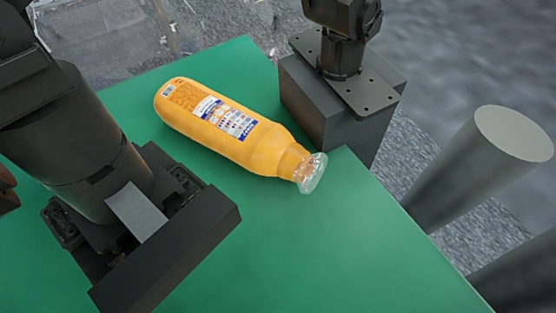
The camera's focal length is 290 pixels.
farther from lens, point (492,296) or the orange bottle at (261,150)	point (492,296)
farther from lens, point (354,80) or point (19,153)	point (354,80)
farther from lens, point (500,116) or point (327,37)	point (500,116)
